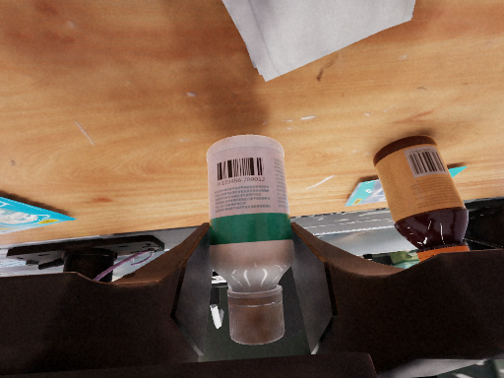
Question: so is the blue printed packet at pixel [16, 217] left of the tool tip or what
(yes/no)
Answer: Yes.

Question: How much approach distance remains between the fingertips and the brown bottle at pixel [406, 183]? Tell me briefly.
Answer: The brown bottle at pixel [406, 183]: 0.030m.

Question: How far ahead of your fingertips is the blue printed packet at pixel [16, 217], counting only the way the gripper faces? Tell me briefly.
Answer: I'd say 0.059m.

Question: how far left or right do the fingers have to go to be in line with the brown bottle at pixel [406, 183]
Tell me briefly.
Answer: My estimate is 0.111m to the right.

